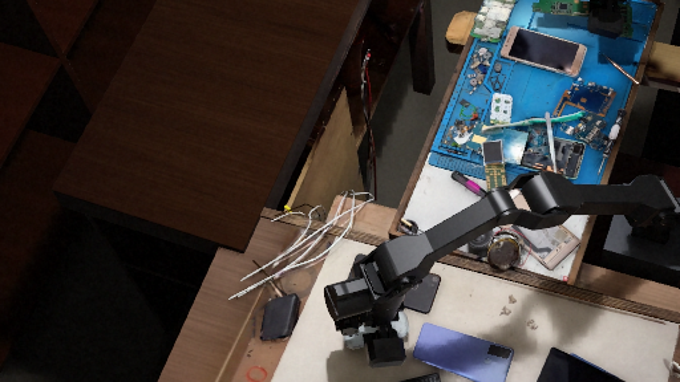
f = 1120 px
Does the shielded green circuit board at <494, 15> sit beyond the 20 ft mark from the camera?
Nope.
The dark phone midframe at <565, 163> from the purple phone at <432, 345>, distance (feet)?
1.4 ft.
From the camera, how far is the blue board at <593, 98> (feet)?
7.0 ft.
How far back from the lens is the purple phone at <432, 345> (feet)?
6.3 ft.
How far is the dark phone midframe at <565, 163> from me, looking through this camera (feet)?
6.8 ft.
What's the z-distance of the rose-gold phone at <565, 57> from the camera (feet)?
7.1 ft.
What's the distance from my viewpoint to the blue repair mat at <519, 82> (feet)?
7.1 ft.
